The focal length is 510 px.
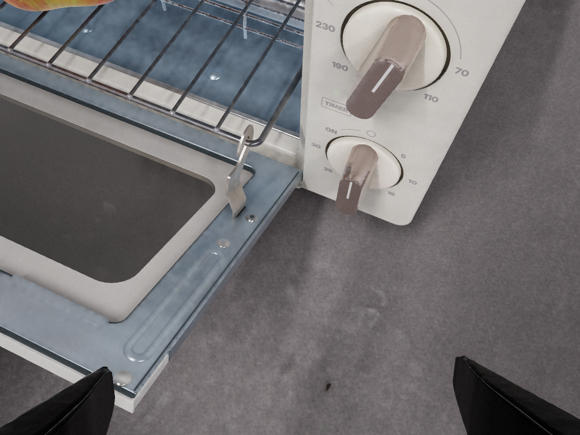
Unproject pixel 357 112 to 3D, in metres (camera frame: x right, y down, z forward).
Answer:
(0.024, -0.037, 0.182)

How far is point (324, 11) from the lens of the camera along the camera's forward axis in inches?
6.96

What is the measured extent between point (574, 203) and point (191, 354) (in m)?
0.250

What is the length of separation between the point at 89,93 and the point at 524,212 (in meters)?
0.274

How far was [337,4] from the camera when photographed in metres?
0.172

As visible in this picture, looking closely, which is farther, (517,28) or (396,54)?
(517,28)

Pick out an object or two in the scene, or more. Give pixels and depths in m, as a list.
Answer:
- oven wire rack (208, 126): 0.232 m

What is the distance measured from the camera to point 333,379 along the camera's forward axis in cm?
27.4

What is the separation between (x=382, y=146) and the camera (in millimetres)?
230

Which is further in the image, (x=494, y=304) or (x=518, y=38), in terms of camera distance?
(x=518, y=38)

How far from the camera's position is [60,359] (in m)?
0.168

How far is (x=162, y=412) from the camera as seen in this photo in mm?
266

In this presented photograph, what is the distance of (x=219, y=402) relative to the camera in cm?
26.8

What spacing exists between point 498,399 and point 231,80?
0.904 ft

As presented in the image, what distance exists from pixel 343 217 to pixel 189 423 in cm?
14.5

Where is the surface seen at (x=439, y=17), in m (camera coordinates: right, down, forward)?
(0.047, -0.062, 0.159)

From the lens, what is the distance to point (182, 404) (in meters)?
0.267

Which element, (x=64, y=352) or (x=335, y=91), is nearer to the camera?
(x=64, y=352)
